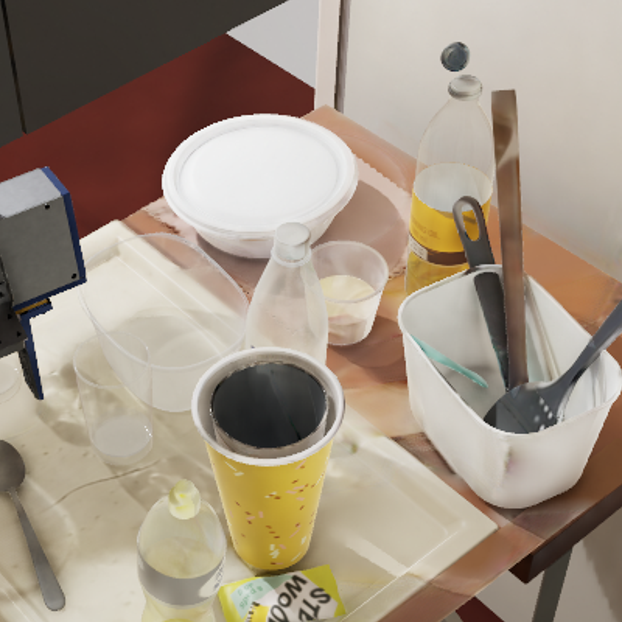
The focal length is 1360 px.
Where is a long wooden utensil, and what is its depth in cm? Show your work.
Pixel: (510, 192)
Opposite edges: (503, 90), (518, 385)
Apparent span = √((518 - 503)² + (385 - 90)²) = 295 px
Real span ≈ 25.5 cm
Depth = focal length · real span / apparent span = 1360 · 25.5 / 295 = 117.6 cm
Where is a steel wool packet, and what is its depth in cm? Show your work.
Pixel: (271, 596)
Opposite edges: (224, 611), (337, 588)
Apparent span = √((337 - 224)² + (611 - 588)²) = 115 px
Real span ≈ 9.6 cm
Depth = focal length · real span / apparent span = 1360 · 9.6 / 115 = 113.5 cm
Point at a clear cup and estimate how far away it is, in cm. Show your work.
Pixel: (118, 417)
Opposite edges: (109, 331), (119, 464)
Apparent span = √((119 - 109)² + (464 - 331)²) = 133 px
Real span ≈ 12.4 cm
Depth = focal length · real span / apparent span = 1360 · 12.4 / 133 = 126.8 cm
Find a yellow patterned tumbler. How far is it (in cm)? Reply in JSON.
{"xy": [276, 509], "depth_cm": 106.3}
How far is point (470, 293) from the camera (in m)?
1.205
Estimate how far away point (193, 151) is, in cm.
144.1
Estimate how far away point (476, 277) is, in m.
1.193
